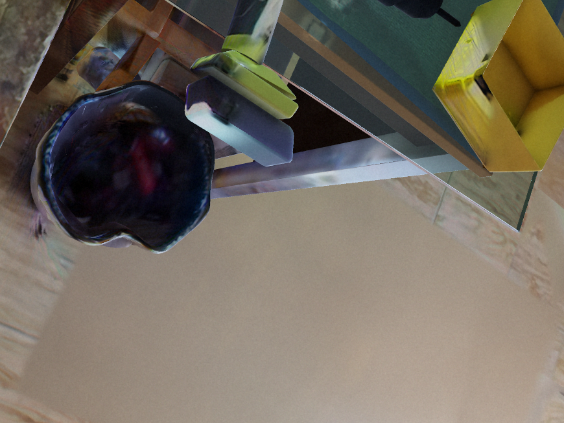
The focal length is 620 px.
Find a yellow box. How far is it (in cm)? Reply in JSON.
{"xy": [500, 67], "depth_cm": 63.7}
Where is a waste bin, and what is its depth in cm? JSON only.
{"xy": [130, 146], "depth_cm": 110.6}
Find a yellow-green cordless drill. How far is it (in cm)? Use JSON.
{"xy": [245, 106], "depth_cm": 50.2}
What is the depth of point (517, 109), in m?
0.65
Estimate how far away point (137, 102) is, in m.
1.00
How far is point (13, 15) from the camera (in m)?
0.74
